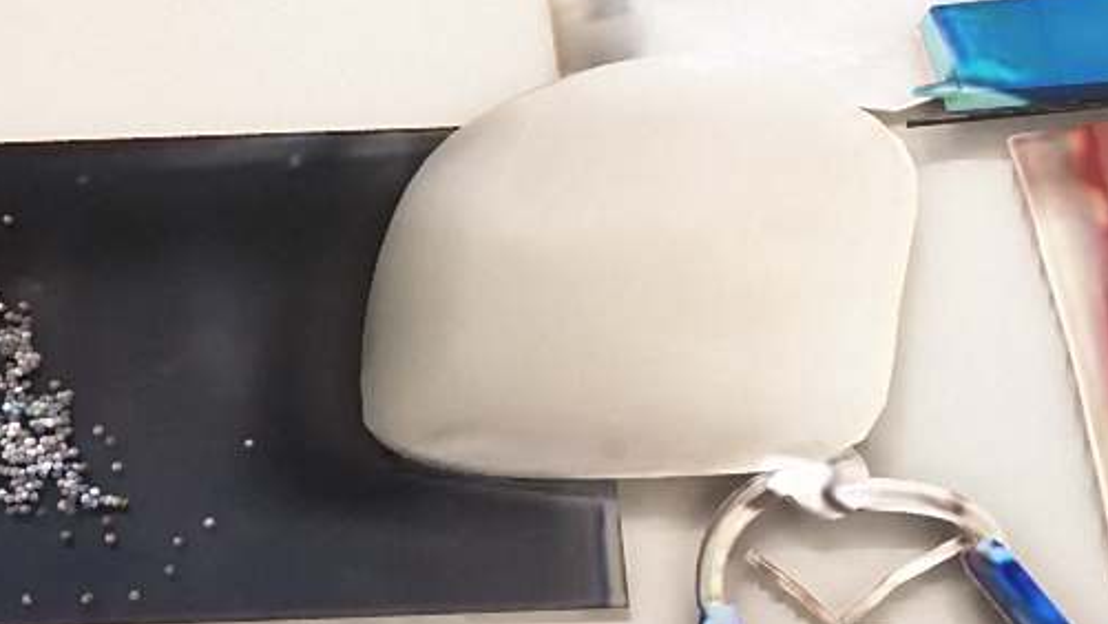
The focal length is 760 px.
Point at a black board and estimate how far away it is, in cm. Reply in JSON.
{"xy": [149, 282], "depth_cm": 16.5}
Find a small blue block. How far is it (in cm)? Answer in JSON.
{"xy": [1009, 43], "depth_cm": 17.0}
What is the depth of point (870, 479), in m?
0.150
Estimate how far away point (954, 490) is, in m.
0.155
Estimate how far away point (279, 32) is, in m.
0.184
